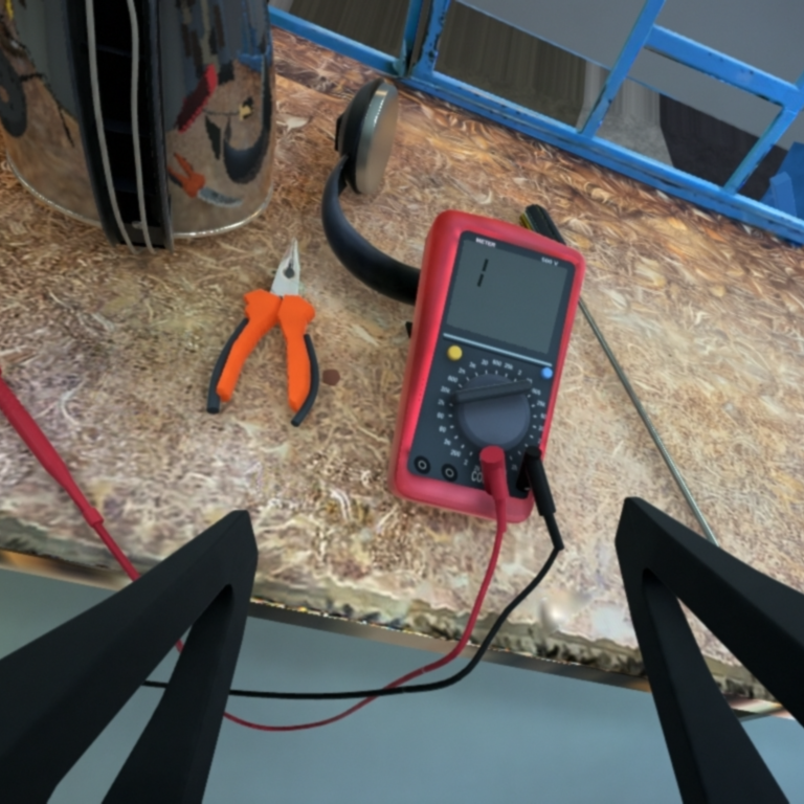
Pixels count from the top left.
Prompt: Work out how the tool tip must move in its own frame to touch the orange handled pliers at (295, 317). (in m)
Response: left: 0.089 / down: 0.049 / forward: 0.242

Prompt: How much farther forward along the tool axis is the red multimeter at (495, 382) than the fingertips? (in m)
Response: 0.165

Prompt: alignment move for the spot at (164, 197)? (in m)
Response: left: 0.139 / up: 0.029

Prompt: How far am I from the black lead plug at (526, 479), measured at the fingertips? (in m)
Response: 0.170

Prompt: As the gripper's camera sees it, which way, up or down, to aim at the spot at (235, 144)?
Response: up

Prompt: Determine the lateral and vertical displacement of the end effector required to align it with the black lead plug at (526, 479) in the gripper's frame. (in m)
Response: right: 0.047 / down: 0.098

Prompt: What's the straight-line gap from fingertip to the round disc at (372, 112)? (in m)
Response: 0.394

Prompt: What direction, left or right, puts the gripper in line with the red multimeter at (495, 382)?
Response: right

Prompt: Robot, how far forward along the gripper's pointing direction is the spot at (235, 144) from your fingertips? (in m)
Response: 0.288

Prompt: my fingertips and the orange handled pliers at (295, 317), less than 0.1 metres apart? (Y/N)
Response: N

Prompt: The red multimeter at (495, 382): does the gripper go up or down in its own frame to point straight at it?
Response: down

